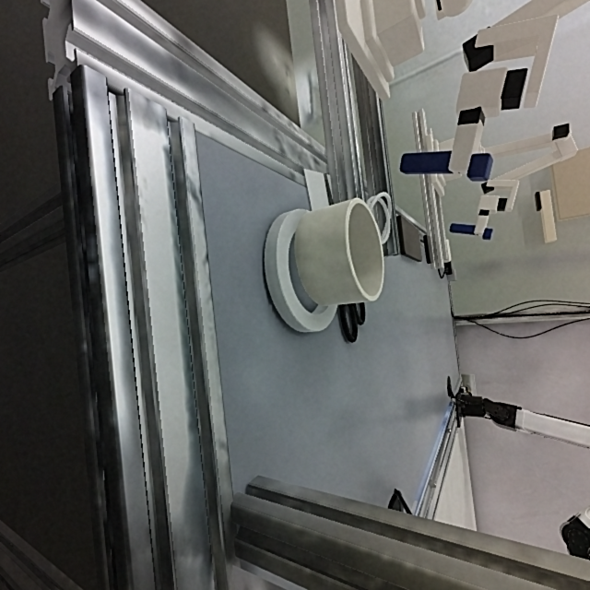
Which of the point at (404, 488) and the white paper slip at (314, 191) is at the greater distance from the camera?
point at (404, 488)
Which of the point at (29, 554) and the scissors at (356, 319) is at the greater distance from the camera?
point at (29, 554)
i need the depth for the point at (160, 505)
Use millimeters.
146
